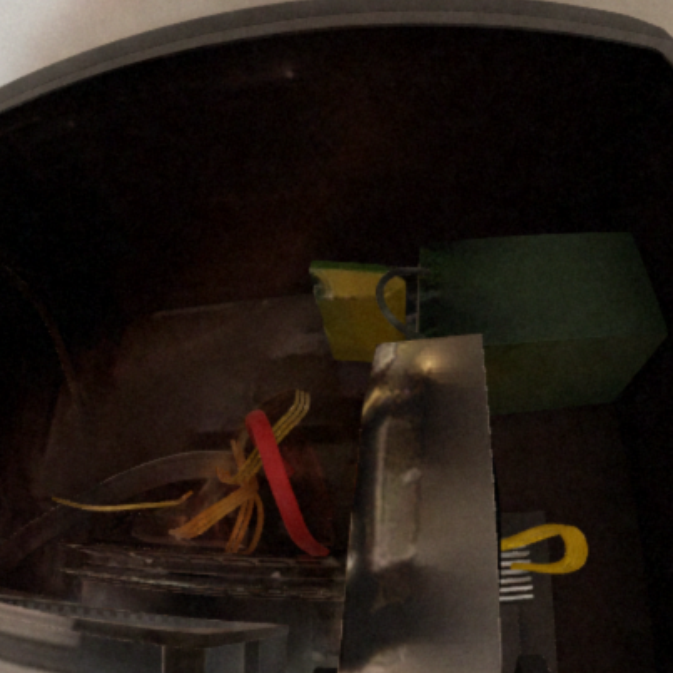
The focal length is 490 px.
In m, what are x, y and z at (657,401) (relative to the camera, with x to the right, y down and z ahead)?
(0.148, 0.026, 0.193)

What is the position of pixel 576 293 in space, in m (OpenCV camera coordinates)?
(0.104, -0.022, 0.197)

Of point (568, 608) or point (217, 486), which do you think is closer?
point (568, 608)

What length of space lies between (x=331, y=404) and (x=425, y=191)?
4.78 inches

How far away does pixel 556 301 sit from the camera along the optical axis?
7.69 inches

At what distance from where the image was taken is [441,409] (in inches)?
4.96

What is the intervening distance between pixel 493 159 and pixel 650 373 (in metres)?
0.127

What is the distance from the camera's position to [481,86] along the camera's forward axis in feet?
0.601

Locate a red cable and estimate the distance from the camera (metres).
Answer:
(296, 531), 0.172 metres

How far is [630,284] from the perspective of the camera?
197 millimetres

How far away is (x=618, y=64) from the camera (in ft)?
0.536

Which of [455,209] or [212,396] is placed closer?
[455,209]

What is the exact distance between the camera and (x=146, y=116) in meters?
0.194

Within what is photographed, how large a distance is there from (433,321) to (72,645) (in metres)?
0.168

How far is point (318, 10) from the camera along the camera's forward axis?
0.547ft

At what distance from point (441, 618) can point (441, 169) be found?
194mm

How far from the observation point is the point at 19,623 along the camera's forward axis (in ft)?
0.289

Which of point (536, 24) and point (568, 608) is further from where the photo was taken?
point (568, 608)

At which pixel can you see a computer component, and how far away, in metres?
(430, 466), 0.118 metres
